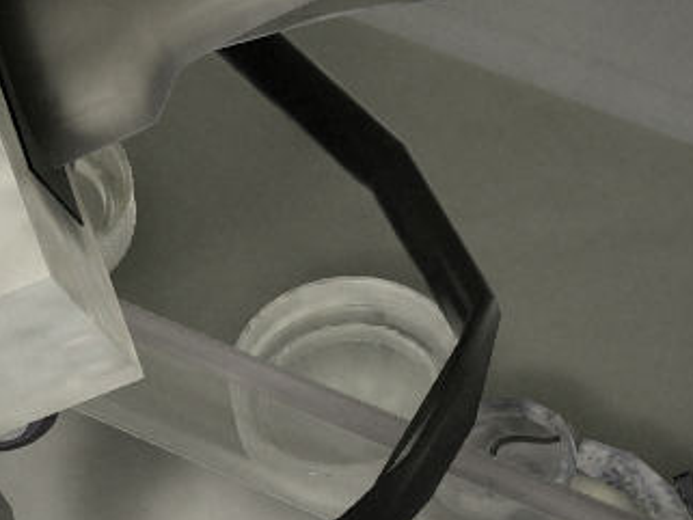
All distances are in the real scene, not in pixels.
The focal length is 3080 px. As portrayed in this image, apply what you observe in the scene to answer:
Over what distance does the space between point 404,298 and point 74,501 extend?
53 millimetres

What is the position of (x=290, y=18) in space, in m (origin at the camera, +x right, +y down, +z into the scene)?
(-0.003, -0.015, 0.190)

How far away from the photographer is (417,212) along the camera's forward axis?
24.1 cm

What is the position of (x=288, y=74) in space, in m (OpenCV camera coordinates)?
(-0.005, -0.015, 0.245)

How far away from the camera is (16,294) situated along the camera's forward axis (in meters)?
0.17

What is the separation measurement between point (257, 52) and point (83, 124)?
0.06 metres

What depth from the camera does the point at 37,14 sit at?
0.19m

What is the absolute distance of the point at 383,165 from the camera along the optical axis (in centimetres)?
24.3

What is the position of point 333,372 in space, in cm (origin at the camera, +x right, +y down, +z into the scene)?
(-0.2, 1.5, 42.5)

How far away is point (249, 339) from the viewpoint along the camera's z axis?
420mm

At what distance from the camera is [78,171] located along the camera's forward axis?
0.45m

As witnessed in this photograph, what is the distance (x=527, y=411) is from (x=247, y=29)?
0.731ft

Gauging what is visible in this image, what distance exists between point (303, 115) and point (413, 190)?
1.1 cm

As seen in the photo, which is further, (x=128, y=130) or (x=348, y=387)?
(x=348, y=387)

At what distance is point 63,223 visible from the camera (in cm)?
18.6

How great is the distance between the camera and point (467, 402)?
0.770 feet

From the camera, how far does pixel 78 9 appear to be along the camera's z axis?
0.615 feet

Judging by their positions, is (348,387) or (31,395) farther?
(348,387)

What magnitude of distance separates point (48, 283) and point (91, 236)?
0.066 feet
